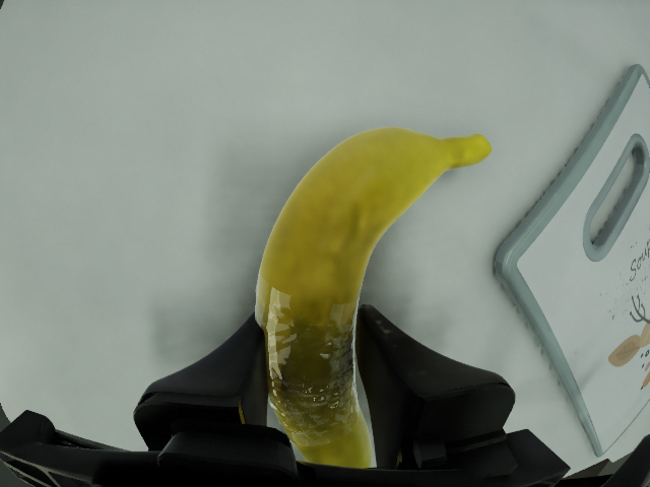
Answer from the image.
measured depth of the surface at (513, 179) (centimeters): 14.2
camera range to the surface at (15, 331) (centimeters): 14.2
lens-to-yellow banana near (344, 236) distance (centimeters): 9.0
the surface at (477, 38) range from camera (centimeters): 12.6
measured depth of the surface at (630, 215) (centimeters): 14.0
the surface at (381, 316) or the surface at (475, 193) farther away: surface at (475, 193)
